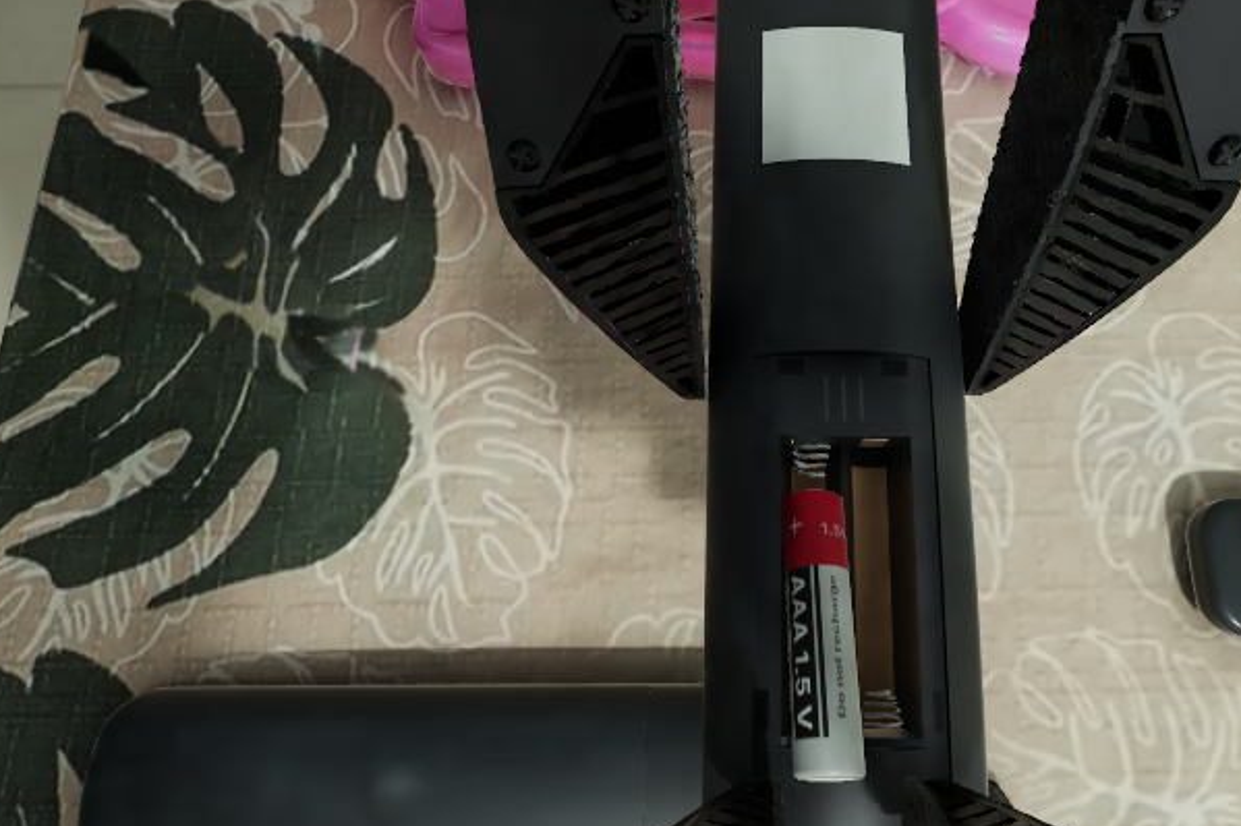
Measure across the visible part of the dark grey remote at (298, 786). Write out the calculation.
Real size ≈ 13.4 cm
Edge pixels: (82, 786), (643, 786)
Apparent size = 643 − 82 = 561 px
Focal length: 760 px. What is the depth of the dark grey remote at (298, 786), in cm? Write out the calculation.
Distance = focal length × real size / apparent size = 760 × 13.4 / 561 = 18.2 cm
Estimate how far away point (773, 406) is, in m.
0.130
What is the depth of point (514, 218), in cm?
10.8
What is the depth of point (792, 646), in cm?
11.6
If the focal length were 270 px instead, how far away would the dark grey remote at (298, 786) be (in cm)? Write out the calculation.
Distance = focal length × real size / apparent size = 270 × 13.4 / 561 = 6.4 cm
